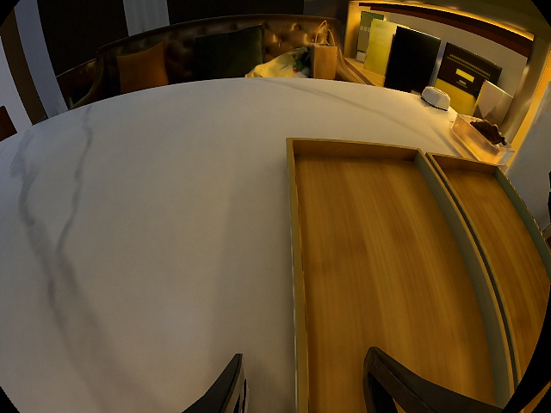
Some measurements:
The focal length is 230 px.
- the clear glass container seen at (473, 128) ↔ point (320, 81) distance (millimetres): 275
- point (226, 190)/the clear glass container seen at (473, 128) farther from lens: clear glass container seen at (473, 128)
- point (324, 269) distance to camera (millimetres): 130
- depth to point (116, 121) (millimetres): 280
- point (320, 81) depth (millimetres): 368
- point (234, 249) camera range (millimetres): 144
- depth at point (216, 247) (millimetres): 145
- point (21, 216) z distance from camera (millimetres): 154
